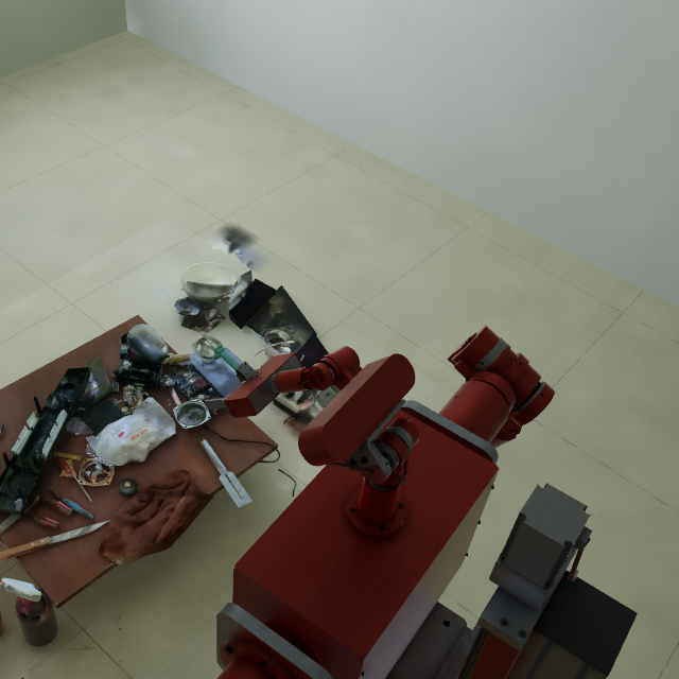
Of the pair the brown cloth @ (167, 516) and the cream bowl @ (206, 290), the one farther out is the cream bowl.
The depth of the dark green triangular sheet @ (94, 396) is 2.2 metres.
The camera sees the black plastic housing @ (38, 455) at a depth of 2.0 metres.
